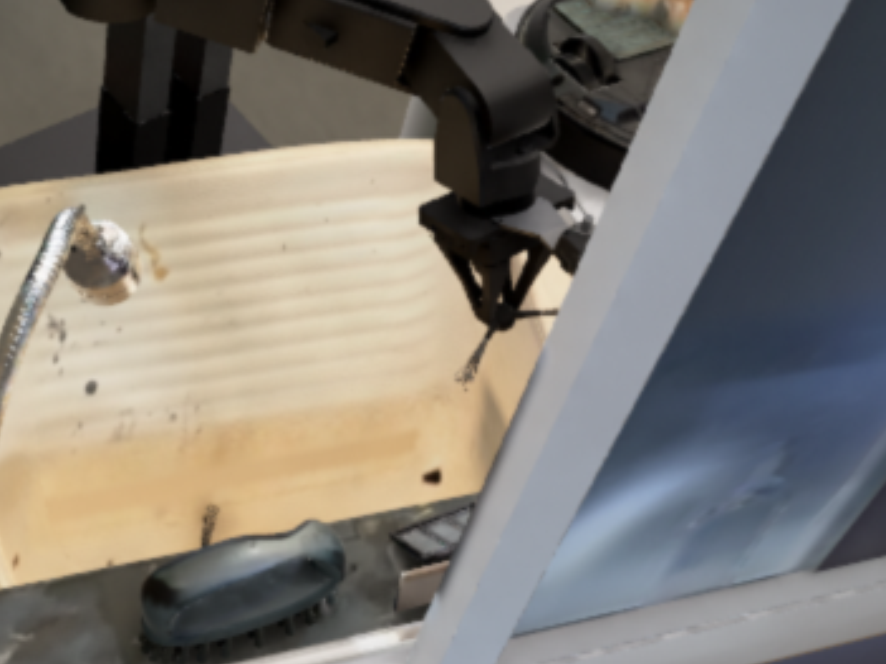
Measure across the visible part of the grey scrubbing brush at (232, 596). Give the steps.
Physical size ≈ 13.0 cm
Edges: (141, 627), (345, 559)
Size in pixels = sqrt((345 - 141)^2 + (627 - 559)^2) = 215 px
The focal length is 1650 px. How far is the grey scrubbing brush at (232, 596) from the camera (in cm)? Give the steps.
Depth = focal length * physical size / size in pixels = 1650 * 13.0 / 215 = 99.8 cm
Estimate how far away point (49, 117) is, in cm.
283.8
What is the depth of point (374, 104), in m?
2.98
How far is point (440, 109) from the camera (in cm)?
116.5
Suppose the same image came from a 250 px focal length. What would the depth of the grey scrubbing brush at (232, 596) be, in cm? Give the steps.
Depth = focal length * physical size / size in pixels = 250 * 13.0 / 215 = 15.1 cm
